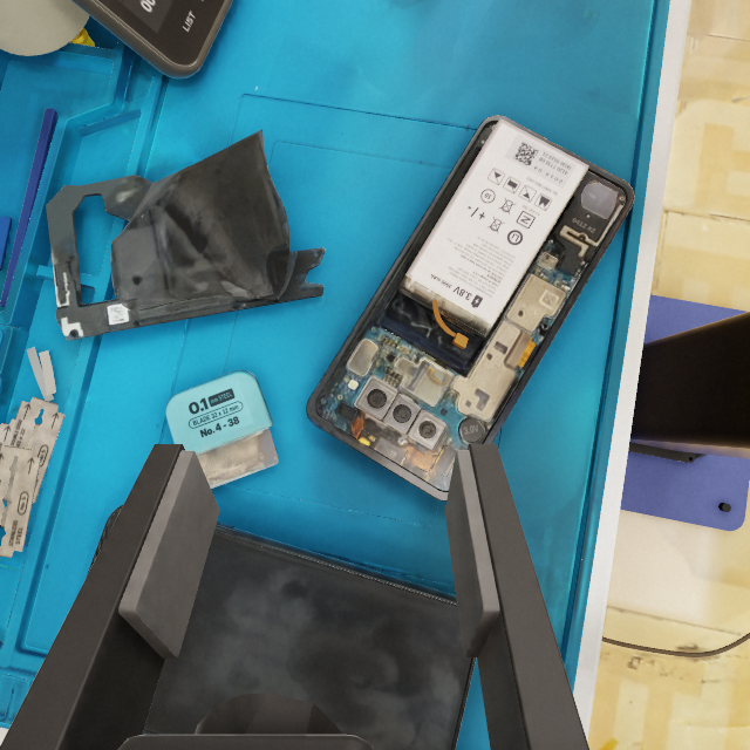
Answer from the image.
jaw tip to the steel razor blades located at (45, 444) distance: 14 cm.
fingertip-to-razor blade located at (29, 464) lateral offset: 13 cm left.
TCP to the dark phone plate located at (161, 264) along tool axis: 10 cm.
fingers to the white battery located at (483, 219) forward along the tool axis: 11 cm.
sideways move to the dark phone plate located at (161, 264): 8 cm left.
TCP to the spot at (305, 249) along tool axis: 11 cm.
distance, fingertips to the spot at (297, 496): 7 cm.
